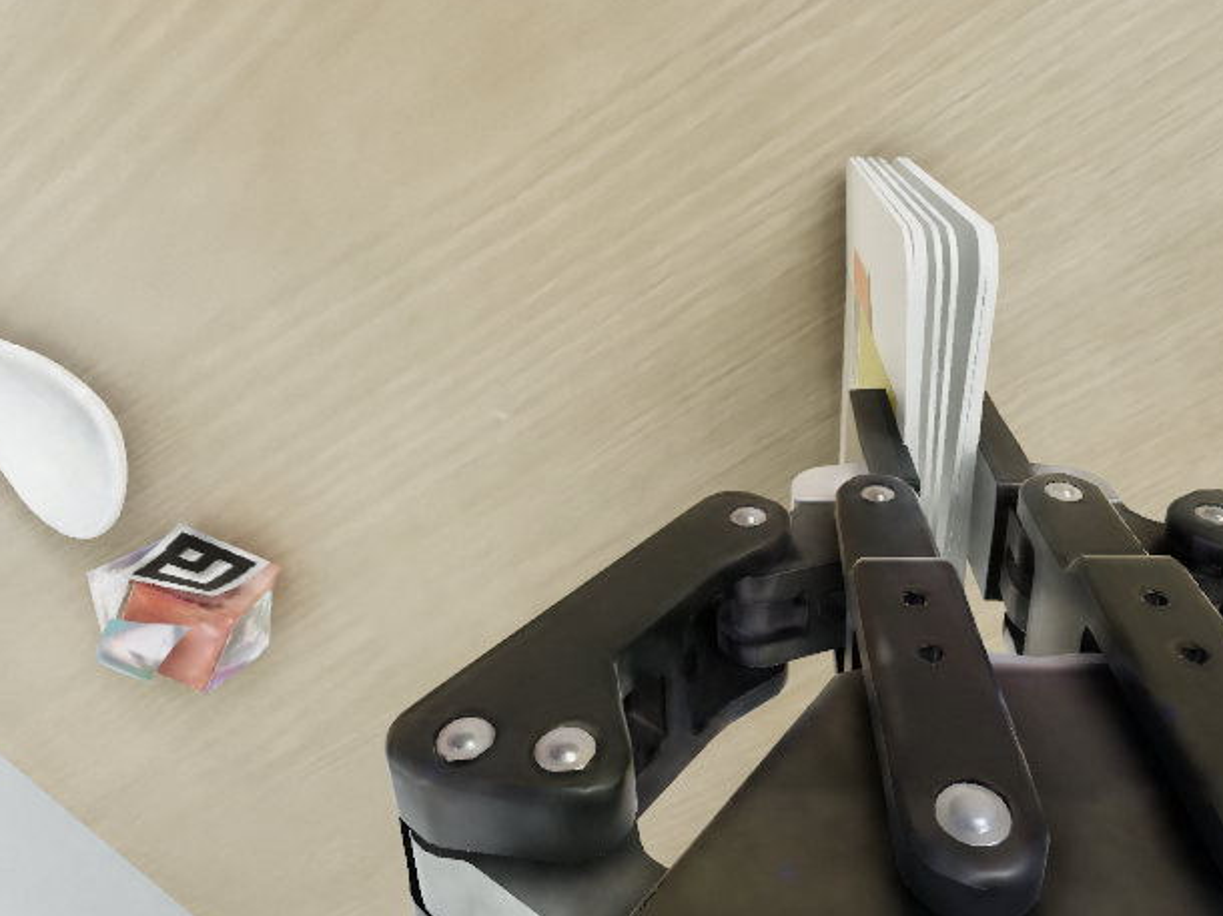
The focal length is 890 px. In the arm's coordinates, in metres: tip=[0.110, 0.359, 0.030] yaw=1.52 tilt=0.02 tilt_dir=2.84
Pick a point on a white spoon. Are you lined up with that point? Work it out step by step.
White spoon: pixel (63, 437)
Going straight down, the gripper lands at: (865, 316)
Gap right in the picture ~ -0.228 m
Gap up in the picture ~ -0.035 m
Picture right, in the arm's axes = (cos(yaw), sin(yaw)) = (cos(1.52), sin(1.52)) = (0.051, 0.999)
Picture up, in the arm's axes = (-sin(yaw), cos(yaw)) = (-0.999, 0.051)
Move = gap right * picture right + gap up * picture up = -0.228 * (0.051, 0.999) + (-0.035) * (-0.999, 0.051) = (0.023, -0.230) m
Goal = tip + move = (0.110, 0.359) + (0.023, -0.230) = (0.133, 0.129) m
Length of the move = sqrt(0.023**2 + (-0.230)**2) = 0.231 m
Lined up (within 0.02 m)? 0.231 >= 0.02, so no
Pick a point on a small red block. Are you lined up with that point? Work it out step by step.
Small red block: pixel (183, 614)
Going straight down, the gripper lands at: (865, 316)
Gap right in the picture ~ -0.188 m
Gap up in the picture ~ -0.078 m
Picture right, in the arm's axes = (cos(yaw), sin(yaw)) = (cos(1.52), sin(1.52)) = (0.051, 0.999)
Picture up, in the arm's axes = (-sin(yaw), cos(yaw)) = (-0.999, 0.051)
Move = gap right * picture right + gap up * picture up = -0.188 * (0.051, 0.999) + (-0.078) * (-0.999, 0.051) = (0.068, -0.192) m
Goal = tip + move = (0.110, 0.359) + (0.068, -0.192) = (0.178, 0.167) m
Length of the move = sqrt(0.068**2 + (-0.192)**2) = 0.204 m
Lined up (within 0.02 m)? 0.204 >= 0.02, so no
